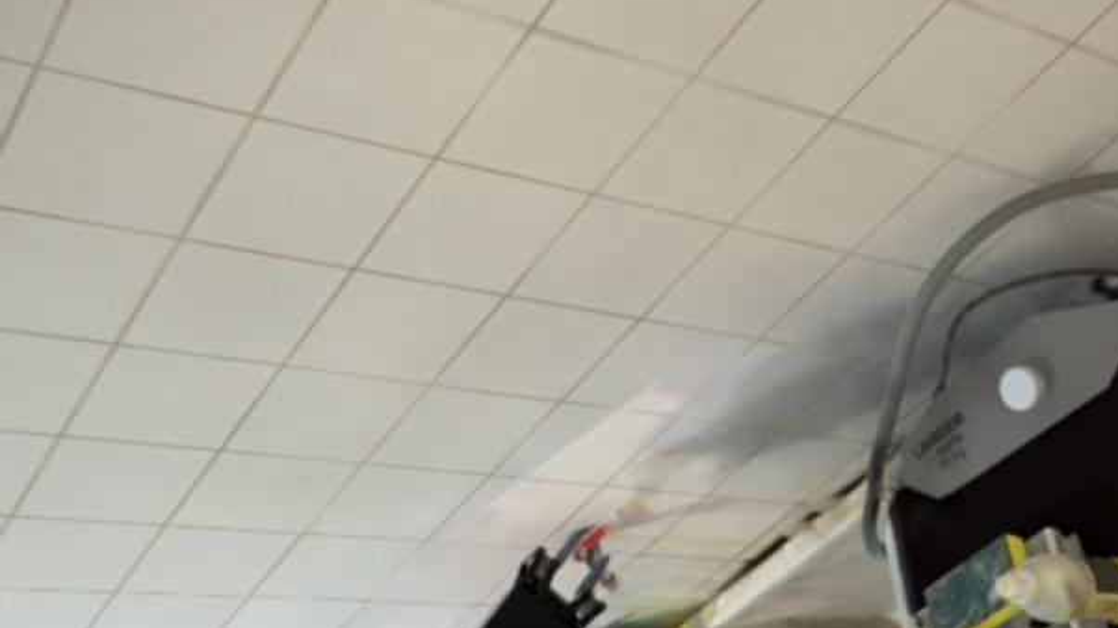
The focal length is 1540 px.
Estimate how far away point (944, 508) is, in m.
1.639
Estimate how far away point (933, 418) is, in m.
1.637
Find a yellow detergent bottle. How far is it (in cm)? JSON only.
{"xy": [1111, 582], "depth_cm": 129.8}
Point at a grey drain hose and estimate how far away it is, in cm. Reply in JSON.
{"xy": [1100, 184], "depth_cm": 145.2}
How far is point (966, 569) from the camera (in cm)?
150.6
